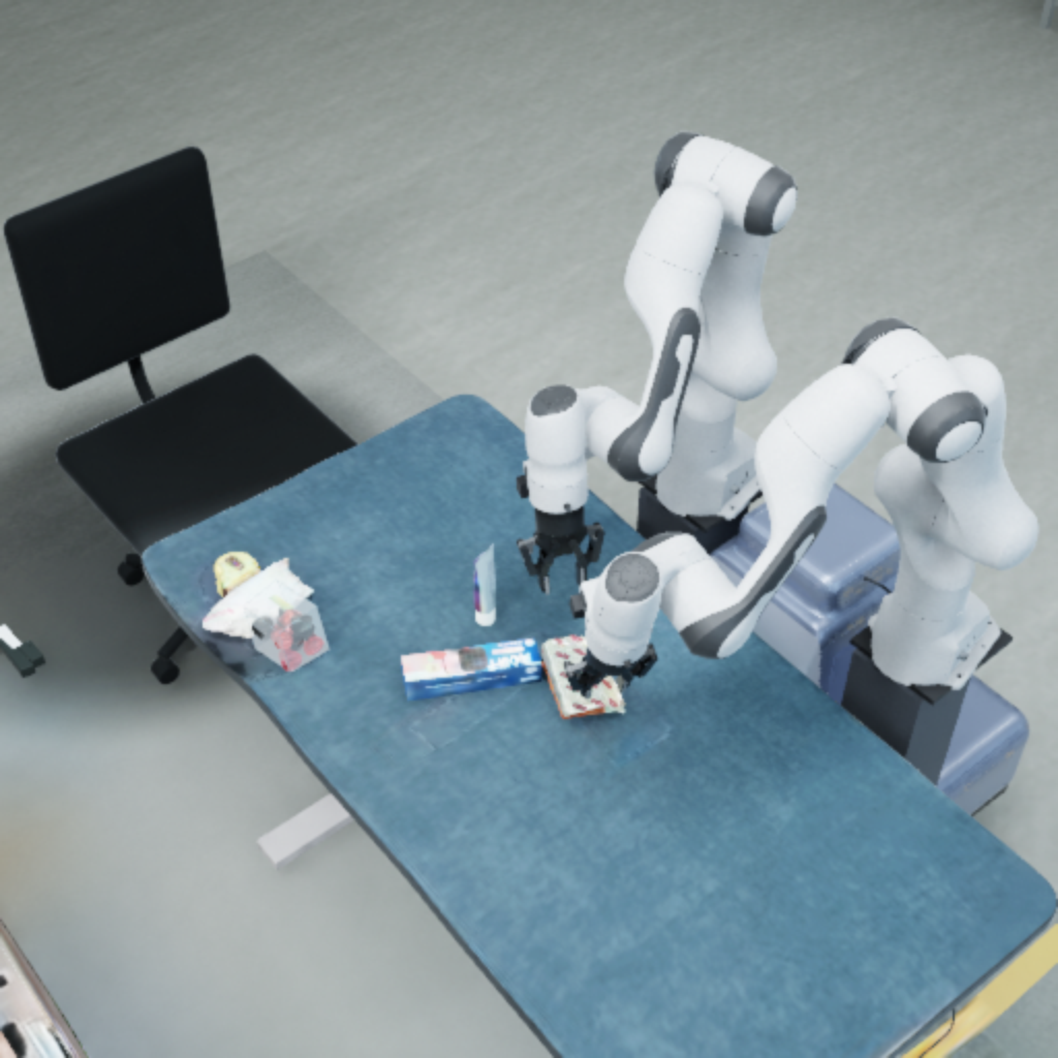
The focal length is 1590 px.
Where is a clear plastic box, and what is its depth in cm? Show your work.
Position in the image: (271, 616)
Endpoints: (258, 593), (311, 660)
Span in the image = √((311 − 258)² + (660 − 593)²) = 85 px
Real span ≈ 14.1 cm
Depth = focal length × real span ÷ span in the image = 1590 × 14.1 ÷ 85 = 263.8 cm
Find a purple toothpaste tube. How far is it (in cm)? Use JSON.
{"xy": [486, 571], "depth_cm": 253.1}
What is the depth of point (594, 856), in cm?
230.1
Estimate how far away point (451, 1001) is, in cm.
295.1
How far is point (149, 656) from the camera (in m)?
3.535
